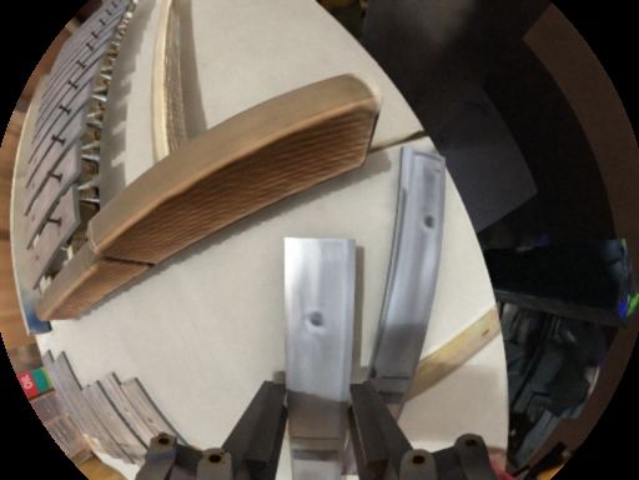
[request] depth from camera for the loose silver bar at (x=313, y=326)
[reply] About 10.2 cm.
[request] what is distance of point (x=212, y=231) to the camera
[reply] About 12.5 cm.
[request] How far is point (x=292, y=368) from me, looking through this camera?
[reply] About 10.1 cm.
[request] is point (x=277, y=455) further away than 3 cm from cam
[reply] Yes.
